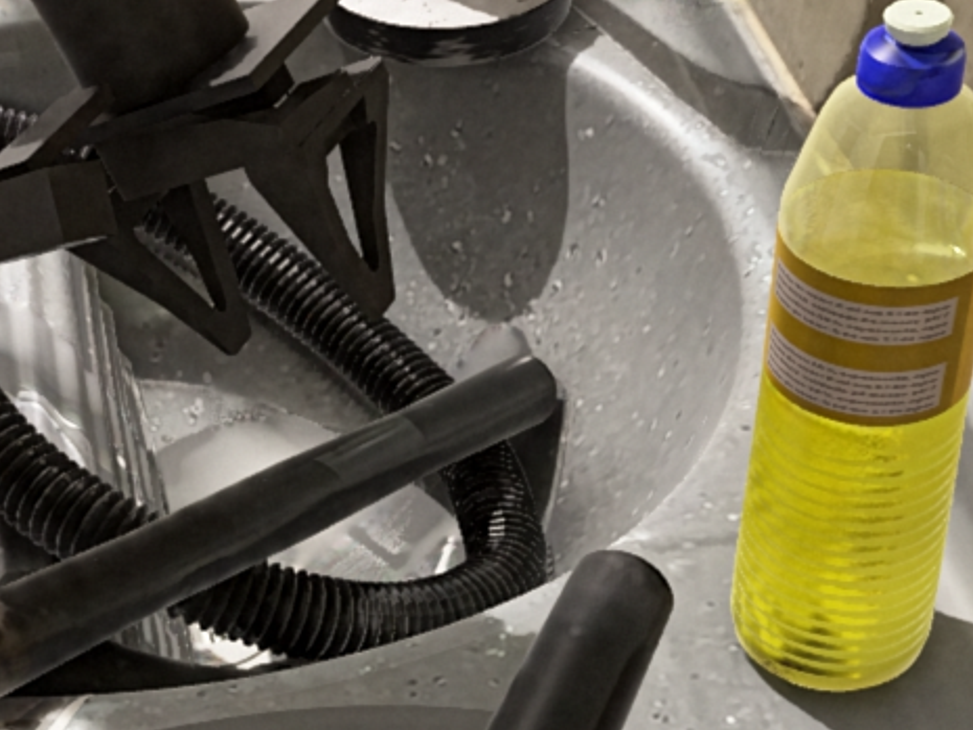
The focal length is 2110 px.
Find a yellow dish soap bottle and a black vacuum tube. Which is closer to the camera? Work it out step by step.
Yellow dish soap bottle: at (852, 295), depth ≈ 59.6 cm
Black vacuum tube: at (323, 492), depth ≈ 86.4 cm
Compare the depths: 59.6 < 86.4
Closer: yellow dish soap bottle
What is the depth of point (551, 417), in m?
1.03
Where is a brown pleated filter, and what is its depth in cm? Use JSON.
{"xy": [444, 9], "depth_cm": 101.4}
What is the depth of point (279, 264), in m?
1.09
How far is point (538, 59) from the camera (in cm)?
102.8
